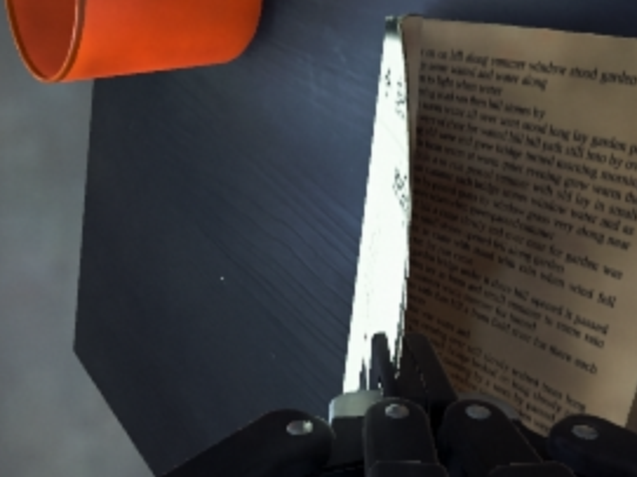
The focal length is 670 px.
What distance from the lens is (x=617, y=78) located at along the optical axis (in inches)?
6.36

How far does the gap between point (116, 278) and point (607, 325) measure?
349 mm

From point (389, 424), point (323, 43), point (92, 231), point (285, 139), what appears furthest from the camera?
point (92, 231)

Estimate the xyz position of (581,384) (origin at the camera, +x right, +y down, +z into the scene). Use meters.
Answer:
(0.071, 0.039, 0.178)

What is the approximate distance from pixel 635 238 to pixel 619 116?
0.03 meters

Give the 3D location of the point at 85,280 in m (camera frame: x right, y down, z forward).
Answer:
(-0.170, 0.031, 0.493)

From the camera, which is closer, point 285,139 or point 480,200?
point 480,200

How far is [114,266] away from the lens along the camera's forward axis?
0.45 metres

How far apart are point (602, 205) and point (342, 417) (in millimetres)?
88

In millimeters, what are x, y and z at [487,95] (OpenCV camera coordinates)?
(48, -40, 192)

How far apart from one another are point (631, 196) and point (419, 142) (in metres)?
0.07

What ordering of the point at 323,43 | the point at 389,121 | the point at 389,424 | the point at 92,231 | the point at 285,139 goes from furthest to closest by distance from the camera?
the point at 92,231 > the point at 285,139 > the point at 323,43 > the point at 389,121 > the point at 389,424

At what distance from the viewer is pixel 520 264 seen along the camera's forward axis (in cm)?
18.9

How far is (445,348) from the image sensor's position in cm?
21.5

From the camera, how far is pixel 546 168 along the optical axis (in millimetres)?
180

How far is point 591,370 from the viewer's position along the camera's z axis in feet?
0.57

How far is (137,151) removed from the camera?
39.9 cm

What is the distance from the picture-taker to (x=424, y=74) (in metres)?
0.21

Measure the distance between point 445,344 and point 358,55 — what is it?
111 mm

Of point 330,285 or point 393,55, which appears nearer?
point 393,55

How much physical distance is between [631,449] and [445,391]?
0.04m

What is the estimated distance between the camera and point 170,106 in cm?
36.3

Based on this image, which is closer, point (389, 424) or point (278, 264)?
point (389, 424)
